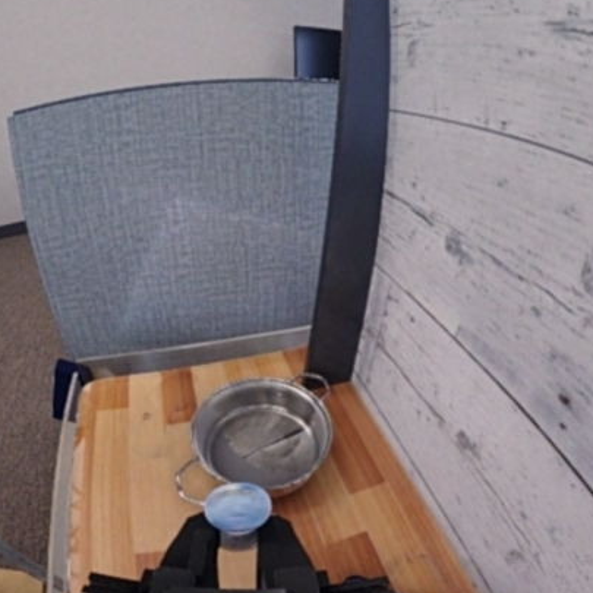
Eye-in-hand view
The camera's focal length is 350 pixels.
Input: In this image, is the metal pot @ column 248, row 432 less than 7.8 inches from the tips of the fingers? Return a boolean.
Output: True
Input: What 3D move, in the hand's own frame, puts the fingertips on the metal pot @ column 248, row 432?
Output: 0.1 inches right, 0.8 inches down and 5.5 inches forward
